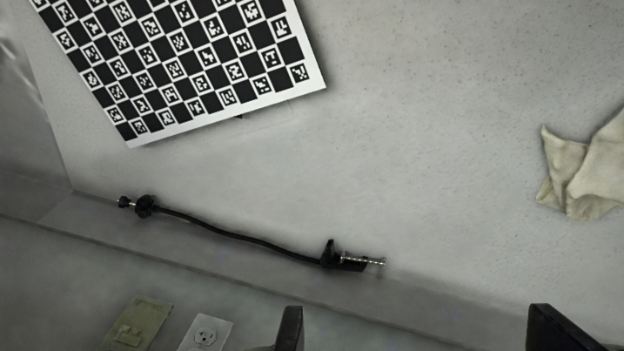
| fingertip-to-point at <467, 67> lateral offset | right 14.6 centimeters |
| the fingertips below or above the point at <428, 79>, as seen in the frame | below |
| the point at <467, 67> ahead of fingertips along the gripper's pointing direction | 39.1 centimeters |
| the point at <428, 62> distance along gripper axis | 39.9 centimeters |
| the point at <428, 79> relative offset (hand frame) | right 10.1 centimeters, up 13.8 centimeters and forward 41.0 centimeters |
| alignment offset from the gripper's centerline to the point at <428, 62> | right 9.7 centimeters and up 15.9 centimeters |
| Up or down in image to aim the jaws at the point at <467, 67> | up |
